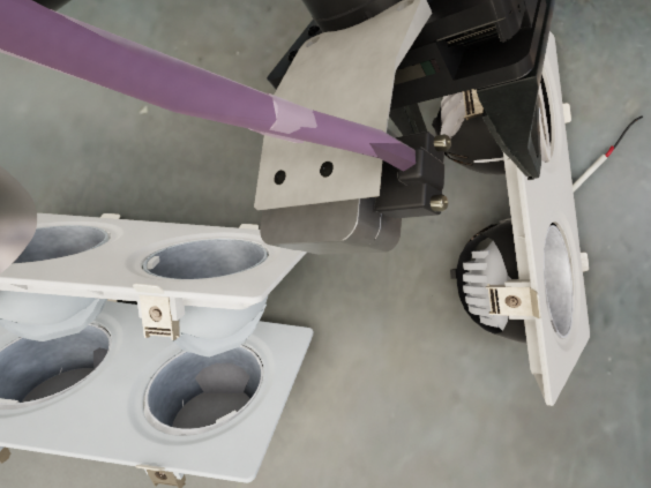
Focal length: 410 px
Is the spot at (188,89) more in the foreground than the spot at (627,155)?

Yep

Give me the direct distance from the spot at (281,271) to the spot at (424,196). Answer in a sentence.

Between the spot at (281,271) and the spot at (424,196), the distance is 20.8 cm.

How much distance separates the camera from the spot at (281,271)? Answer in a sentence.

The distance between the lens and the spot at (281,271) is 30.7 cm.

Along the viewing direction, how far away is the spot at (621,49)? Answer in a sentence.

From the viewpoint of this photo, the spot at (621,49) is 30.7 cm away.

